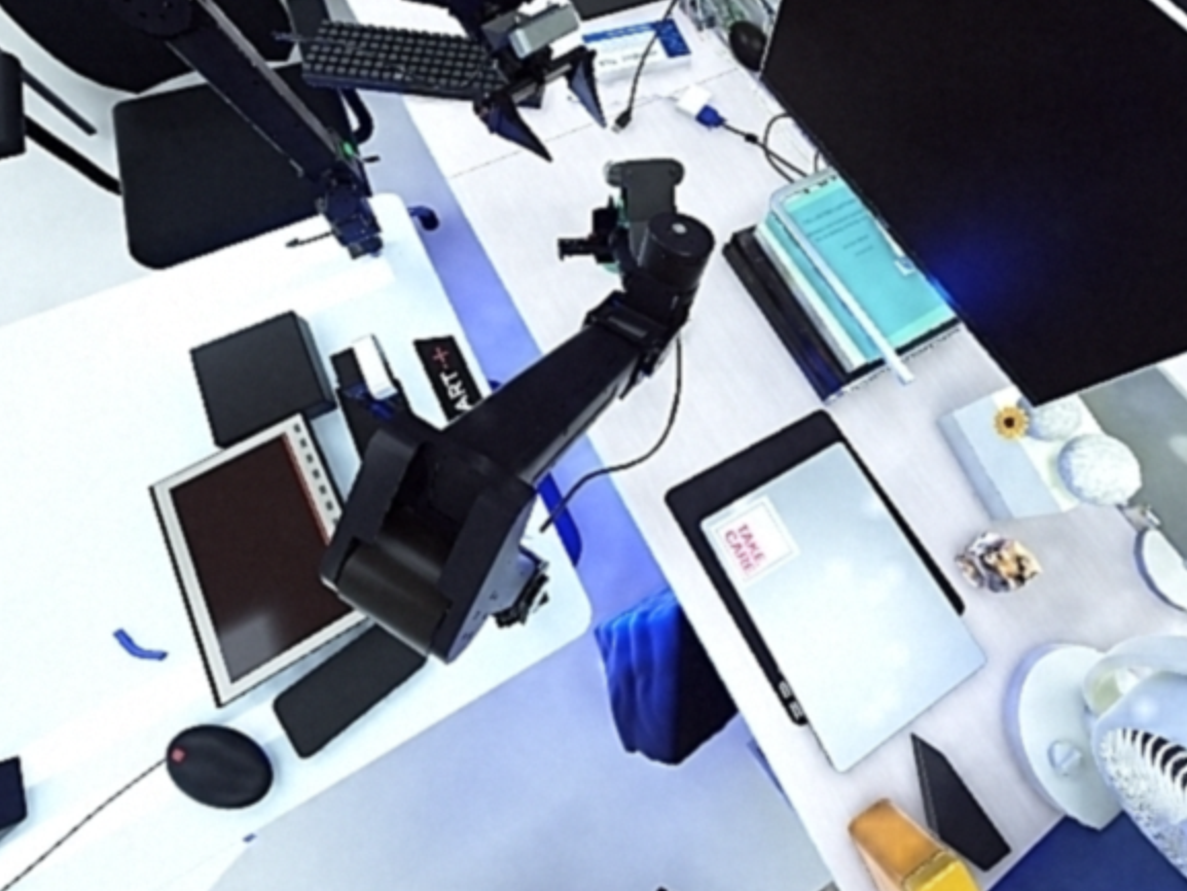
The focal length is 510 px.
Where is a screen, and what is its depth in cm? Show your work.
Pixel: (270, 482)
Opposite edges: (231, 446), (298, 661)
Apparent size = √((298 - 231)² + (661 - 446)²) = 225 px
True size ≈ 28.9 cm
Depth = focal length × true size / apparent size = 510 × 28.9 / 225 = 65.5 cm
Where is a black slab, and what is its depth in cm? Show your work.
Pixel: (365, 673)
Opposite edges: (327, 659), (366, 711)
Apparent size = √((366 - 327)² + (711 - 659)²) = 65 px
True size ≈ 7.9 cm
Depth = focal length × true size / apparent size = 510 × 7.9 / 65 = 62.0 cm
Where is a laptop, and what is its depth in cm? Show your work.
Pixel: (790, 548)
Opposite edges: (767, 650), (921, 558)
Apparent size = √((921 - 767)² + (650 - 558)²) = 179 px
True size ≈ 23.1 cm
Depth = focal length × true size / apparent size = 510 × 23.1 / 179 = 65.8 cm
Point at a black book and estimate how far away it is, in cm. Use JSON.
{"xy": [774, 280], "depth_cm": 75.0}
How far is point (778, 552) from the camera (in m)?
0.64
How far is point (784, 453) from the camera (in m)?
0.70
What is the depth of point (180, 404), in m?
0.73
